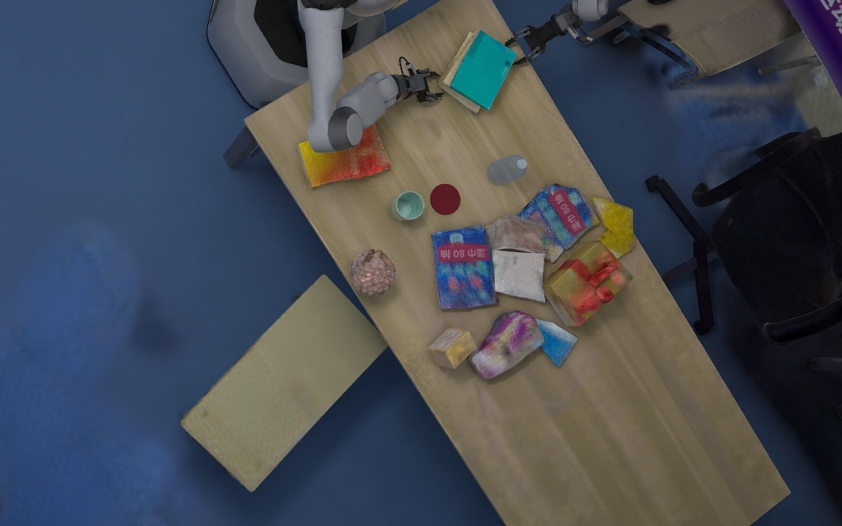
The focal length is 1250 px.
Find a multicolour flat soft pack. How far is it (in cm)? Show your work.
Location: (557, 202)
Opposite edges: (537, 193), (580, 235)
Size in pixels = √((580 − 537)² + (235 − 193)²) = 60 px
Actual size ≈ 18.0 cm
Distance from the camera = focal length × actual size / size in pixels = 1250 × 18.0 / 60 = 375.0 cm
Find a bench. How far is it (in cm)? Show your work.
Location: (267, 387)
Opposite edges: (213, 456), (357, 308)
Size in pixels = √((357 − 213)² + (456 − 308)²) = 206 px
Actual size ≈ 61.9 cm
Distance from the camera = focal length × actual size / size in pixels = 1250 × 61.9 / 206 = 375.6 cm
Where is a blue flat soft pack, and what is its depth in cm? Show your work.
Location: (464, 269)
Opposite edges: (458, 229), (469, 307)
Size in pixels = √((469 − 458)² + (307 − 229)²) = 79 px
Actual size ≈ 22.8 cm
Distance from the camera = focal length × actual size / size in pixels = 1250 × 22.8 / 79 = 360.8 cm
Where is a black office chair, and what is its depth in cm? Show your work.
Location: (784, 246)
Opposite edges: (745, 170), (772, 345)
Size in pixels = √((772 − 745)² + (345 − 170)²) = 177 px
Actual size ≈ 57.2 cm
Distance from the camera = focal length × actual size / size in pixels = 1250 × 57.2 / 177 = 404.0 cm
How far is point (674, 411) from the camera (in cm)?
378.4
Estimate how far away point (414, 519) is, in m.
4.289
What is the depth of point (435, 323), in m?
3.598
